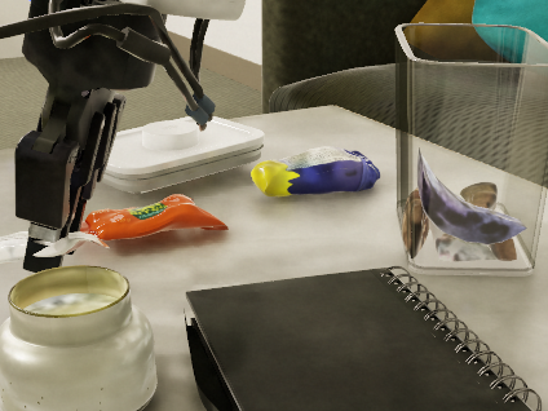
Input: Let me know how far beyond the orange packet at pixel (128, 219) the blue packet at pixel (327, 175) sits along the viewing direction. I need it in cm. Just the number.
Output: 10.3
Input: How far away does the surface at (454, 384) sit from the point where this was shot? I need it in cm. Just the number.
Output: 45.3
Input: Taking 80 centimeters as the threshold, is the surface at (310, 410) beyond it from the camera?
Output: No.
